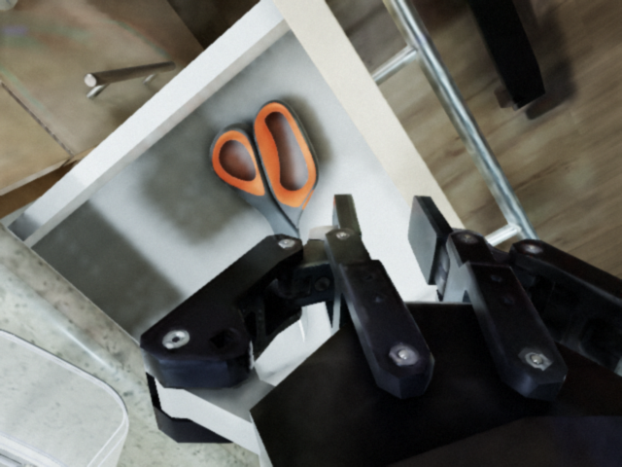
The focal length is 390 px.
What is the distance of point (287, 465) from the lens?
0.066 meters

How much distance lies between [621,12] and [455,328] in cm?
113.0

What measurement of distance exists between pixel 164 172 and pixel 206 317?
23.7 centimetres

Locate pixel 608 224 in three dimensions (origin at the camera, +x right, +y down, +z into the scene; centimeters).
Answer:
(82.1, -2.5, 108.5)

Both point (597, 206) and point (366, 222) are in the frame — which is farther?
point (597, 206)

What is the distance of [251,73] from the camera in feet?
0.874

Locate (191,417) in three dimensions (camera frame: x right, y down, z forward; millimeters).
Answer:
(-26, 40, 86)

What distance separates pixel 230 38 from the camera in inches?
7.39

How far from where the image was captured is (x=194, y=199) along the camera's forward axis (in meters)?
0.309

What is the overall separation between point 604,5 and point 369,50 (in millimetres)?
512

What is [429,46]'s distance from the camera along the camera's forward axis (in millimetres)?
210

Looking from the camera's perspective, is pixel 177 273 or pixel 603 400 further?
pixel 177 273

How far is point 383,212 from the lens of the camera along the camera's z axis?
30.7 centimetres

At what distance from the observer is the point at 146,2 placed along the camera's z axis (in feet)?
2.258

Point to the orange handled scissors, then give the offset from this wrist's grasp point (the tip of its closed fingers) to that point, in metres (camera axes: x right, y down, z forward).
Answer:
[274,204], offset (-0.057, -0.014, 0.120)

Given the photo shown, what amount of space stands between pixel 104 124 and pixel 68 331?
0.850 feet

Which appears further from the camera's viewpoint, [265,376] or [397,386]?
[265,376]

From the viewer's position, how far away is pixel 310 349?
372mm
